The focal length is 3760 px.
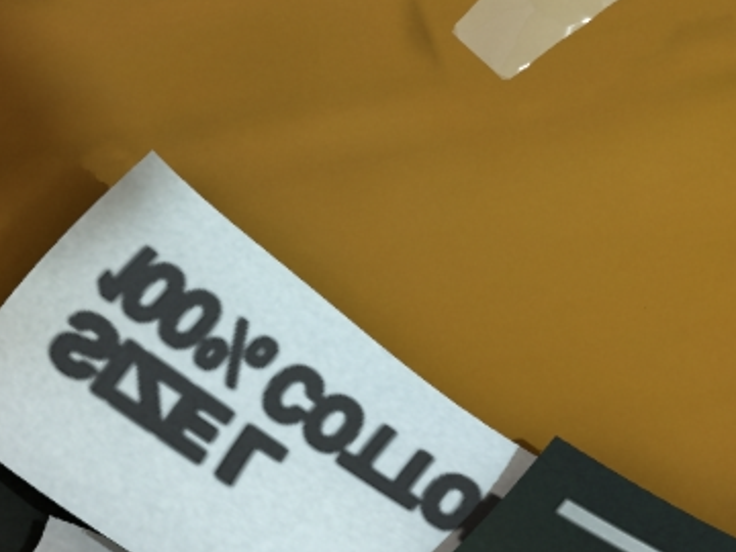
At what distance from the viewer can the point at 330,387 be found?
16.71 inches

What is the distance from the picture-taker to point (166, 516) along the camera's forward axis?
40.9 cm

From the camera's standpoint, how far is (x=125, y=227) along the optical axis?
1.410ft

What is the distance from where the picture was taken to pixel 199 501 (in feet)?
1.347

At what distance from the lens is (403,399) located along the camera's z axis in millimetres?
427

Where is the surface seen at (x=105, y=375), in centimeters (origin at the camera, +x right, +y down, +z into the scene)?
(-2.9, 1.1, 41.9)

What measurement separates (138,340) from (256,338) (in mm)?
14

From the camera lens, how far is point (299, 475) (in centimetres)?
41.5

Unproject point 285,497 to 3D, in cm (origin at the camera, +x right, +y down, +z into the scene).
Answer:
(-0.9, 2.4, 41.2)

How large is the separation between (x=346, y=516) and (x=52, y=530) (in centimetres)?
3.2

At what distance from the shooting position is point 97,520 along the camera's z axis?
409 millimetres

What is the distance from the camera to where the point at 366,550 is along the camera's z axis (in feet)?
1.341

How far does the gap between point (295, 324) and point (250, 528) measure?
3.0 centimetres
